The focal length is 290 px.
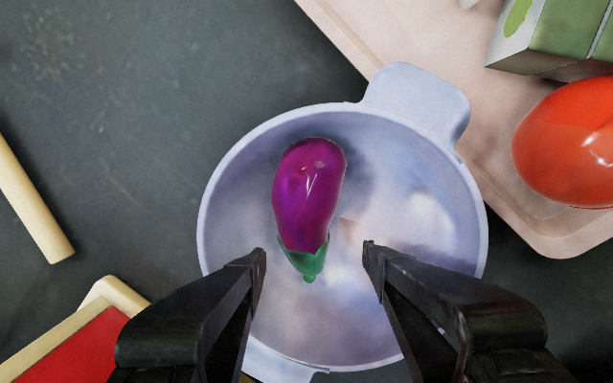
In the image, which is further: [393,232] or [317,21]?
[393,232]

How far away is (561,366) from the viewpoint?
0.067 metres

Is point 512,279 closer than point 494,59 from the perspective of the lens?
No

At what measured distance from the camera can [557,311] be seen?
0.561 ft

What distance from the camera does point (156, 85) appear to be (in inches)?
6.72

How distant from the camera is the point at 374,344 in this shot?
14.3 cm

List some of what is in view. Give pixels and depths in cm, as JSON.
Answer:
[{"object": "purple toy eggplant", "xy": [305, 232], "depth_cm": 14.1}]

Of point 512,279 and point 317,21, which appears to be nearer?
point 317,21

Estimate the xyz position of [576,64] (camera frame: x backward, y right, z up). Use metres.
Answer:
(-0.117, 0.108, 0.051)

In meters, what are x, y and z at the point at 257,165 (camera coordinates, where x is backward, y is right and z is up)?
(-0.147, -0.025, 0.013)

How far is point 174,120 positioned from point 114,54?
1.98 inches

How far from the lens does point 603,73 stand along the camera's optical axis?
119 mm

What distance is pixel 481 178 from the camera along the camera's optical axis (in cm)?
14.7

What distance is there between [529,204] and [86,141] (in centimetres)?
26.3

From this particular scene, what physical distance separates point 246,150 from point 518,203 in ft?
0.480

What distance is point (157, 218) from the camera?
7.46 inches

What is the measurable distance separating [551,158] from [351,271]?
0.110 m

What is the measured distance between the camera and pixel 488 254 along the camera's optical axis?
169 millimetres
